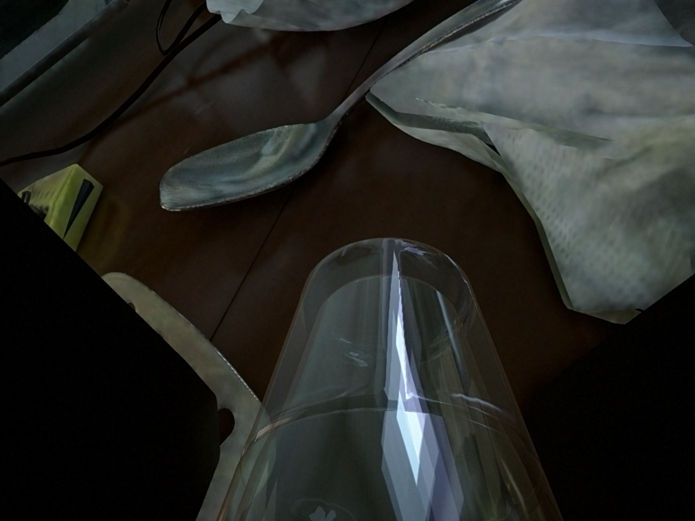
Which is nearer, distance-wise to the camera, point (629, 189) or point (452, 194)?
point (629, 189)

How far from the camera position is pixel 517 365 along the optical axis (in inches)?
4.41

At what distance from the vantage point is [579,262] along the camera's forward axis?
0.314 feet

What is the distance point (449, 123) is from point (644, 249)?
0.070 metres

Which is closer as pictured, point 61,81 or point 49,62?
point 49,62

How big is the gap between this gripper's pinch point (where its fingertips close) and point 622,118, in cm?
6.9

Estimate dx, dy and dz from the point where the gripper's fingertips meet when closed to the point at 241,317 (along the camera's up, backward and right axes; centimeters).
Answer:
(1.0, -7.2, -3.6)

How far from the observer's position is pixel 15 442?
0.038 meters

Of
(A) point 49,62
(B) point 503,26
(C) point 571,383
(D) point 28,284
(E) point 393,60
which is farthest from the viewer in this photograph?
(A) point 49,62

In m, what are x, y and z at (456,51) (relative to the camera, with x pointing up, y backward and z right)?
(0.050, -0.128, 0.026)

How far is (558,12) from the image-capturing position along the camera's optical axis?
0.375 ft

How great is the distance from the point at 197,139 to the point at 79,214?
0.211ft

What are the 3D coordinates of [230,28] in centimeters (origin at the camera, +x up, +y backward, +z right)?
(13.4, -31.0, -6.8)

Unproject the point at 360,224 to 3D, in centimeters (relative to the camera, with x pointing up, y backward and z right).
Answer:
(1.1, -16.0, 0.4)

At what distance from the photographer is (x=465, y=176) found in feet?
0.495

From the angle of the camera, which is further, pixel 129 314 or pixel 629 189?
pixel 629 189

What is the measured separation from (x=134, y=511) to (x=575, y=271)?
79 mm

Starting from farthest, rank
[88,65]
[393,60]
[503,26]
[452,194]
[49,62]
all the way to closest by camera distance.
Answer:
1. [88,65]
2. [49,62]
3. [393,60]
4. [452,194]
5. [503,26]

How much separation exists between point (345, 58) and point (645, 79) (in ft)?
0.493

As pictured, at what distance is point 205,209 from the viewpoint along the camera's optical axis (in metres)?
0.207

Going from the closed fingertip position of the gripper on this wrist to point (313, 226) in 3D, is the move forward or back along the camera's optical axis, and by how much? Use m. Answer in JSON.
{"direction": "forward", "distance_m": 0.080}

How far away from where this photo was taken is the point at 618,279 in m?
0.088

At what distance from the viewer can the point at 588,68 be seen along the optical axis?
104 millimetres

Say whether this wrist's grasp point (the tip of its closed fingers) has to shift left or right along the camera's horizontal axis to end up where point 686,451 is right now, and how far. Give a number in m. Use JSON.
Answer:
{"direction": "right", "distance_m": 0.027}

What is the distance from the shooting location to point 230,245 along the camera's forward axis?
0.609 ft

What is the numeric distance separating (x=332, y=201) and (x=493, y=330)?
0.243 ft

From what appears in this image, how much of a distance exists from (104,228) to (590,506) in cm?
22.5
